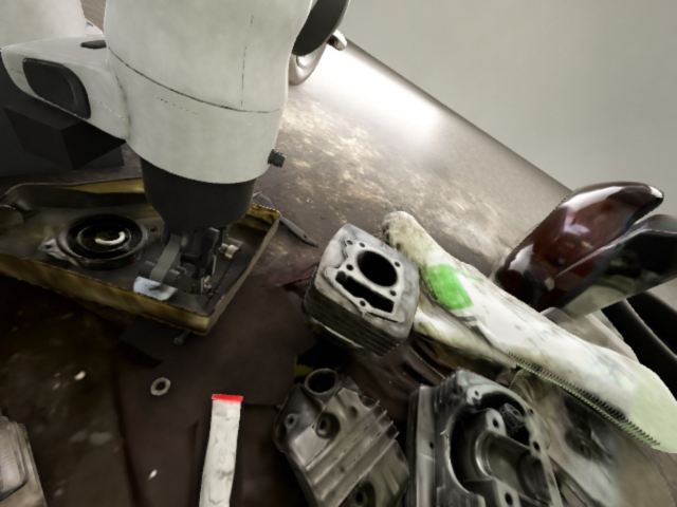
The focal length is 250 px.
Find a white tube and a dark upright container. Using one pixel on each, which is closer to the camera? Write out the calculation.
White tube: pixel (220, 433), depth: about 22.5 cm
Dark upright container: pixel (654, 240), depth: about 40.0 cm
Compare the depths: 22.5 < 40.0
Closer to the camera: white tube
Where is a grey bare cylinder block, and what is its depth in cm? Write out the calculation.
Position in the image: (353, 290)
Edges: (315, 267), (413, 320)
Size in pixels = sqrt((413 - 315)^2 + (320 - 267)^2) = 111 px
Actual size: about 13.0 cm
Depth = focal length * actual size / size in pixels = 250 * 13.0 / 111 = 29.3 cm
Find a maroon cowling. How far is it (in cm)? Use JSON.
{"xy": [609, 218], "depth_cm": 48.2}
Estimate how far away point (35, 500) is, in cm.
16.2
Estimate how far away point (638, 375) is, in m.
0.39
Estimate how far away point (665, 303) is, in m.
0.80
